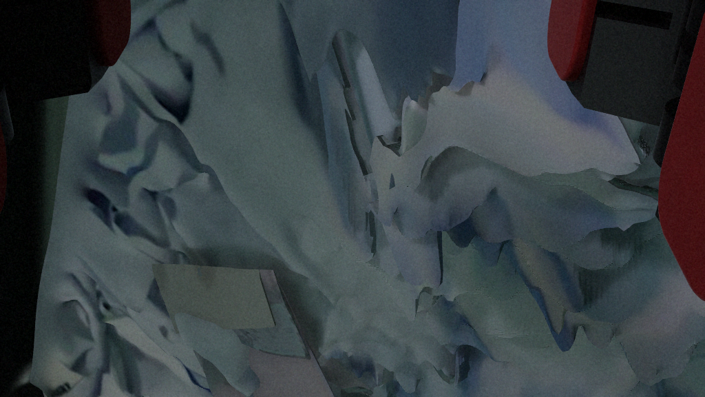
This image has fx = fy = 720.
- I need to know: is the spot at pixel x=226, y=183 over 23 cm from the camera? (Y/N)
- Y
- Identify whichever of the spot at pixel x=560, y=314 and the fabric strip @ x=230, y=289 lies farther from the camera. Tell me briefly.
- the fabric strip @ x=230, y=289
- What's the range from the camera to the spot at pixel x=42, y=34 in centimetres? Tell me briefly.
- Somewhere near 12.6 cm.
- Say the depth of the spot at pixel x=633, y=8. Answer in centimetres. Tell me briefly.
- 13.7 cm, roughly.
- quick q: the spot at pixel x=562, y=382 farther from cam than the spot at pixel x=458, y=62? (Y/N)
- Y
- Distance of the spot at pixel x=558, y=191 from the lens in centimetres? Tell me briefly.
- Looks like 27.6 cm.
